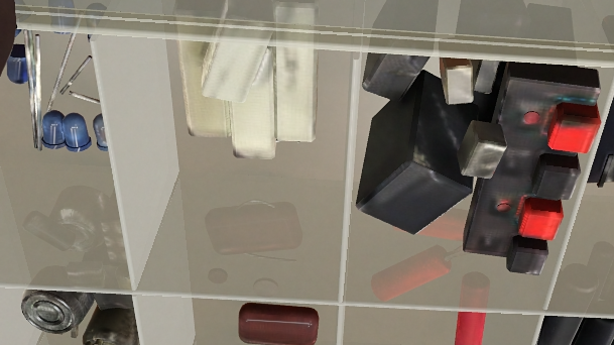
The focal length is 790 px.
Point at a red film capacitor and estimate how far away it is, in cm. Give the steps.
Location: (297, 331)
Edges: (238, 322), (318, 328)
Size in the image = √((318 - 238)² + (328 - 322)²) = 80 px
Actual size ≈ 2.3 cm
Distance from the camera = focal length · actual size / size in the image = 790 · 2.3 / 80 = 22.7 cm
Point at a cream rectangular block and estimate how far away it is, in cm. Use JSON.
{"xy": [289, 116], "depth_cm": 17.8}
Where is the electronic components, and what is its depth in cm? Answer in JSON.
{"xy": [32, 79], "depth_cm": 17.7}
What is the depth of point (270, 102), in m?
0.175
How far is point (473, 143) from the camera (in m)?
0.141
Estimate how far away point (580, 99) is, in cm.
14.4
